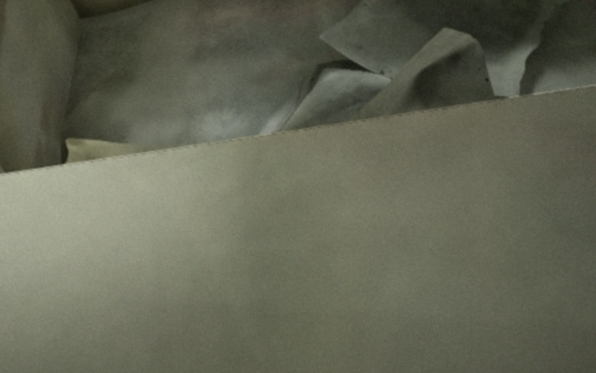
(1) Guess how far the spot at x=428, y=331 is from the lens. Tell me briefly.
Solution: Estimated at 0.089 m.
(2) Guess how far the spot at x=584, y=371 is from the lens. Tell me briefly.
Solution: Estimated at 0.080 m.
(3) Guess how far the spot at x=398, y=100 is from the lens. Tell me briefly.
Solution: Estimated at 0.174 m.
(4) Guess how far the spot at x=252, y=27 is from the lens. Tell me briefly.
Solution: Estimated at 0.227 m.
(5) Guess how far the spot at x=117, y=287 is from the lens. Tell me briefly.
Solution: Estimated at 0.107 m.
